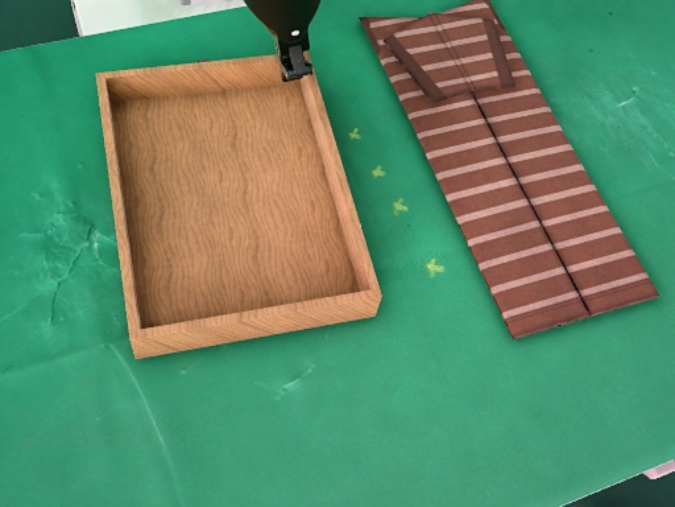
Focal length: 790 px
### Measure the box at [193, 193] to the point at [251, 192], straight line. No need to be exact. Write numbers in words.
five centimetres

### What's the range from the camera to the striped shirt at [464, 79]? No need to be exact. Write numbers in words.
eighty-three centimetres

### Work out how far the striped shirt at [464, 79] is from the point at [172, 144]. No need to be exact. Write numbers in words.
thirty-one centimetres

### How much more distant from the viewpoint is the point at [642, 478] than the point at [618, 255]? No need to be exact. Write numbers in words.
sixty centimetres

### What's the distance from my viewpoint to the box at [193, 193]? No need to be exact. Write numbers in words.
seventy-four centimetres

### Would you say the point at [251, 192] sits under 200 centimetres away from the camera? Answer yes or no.
yes

### Which is the more faraway one, the point at [452, 62] or the point at [288, 74]?
the point at [452, 62]

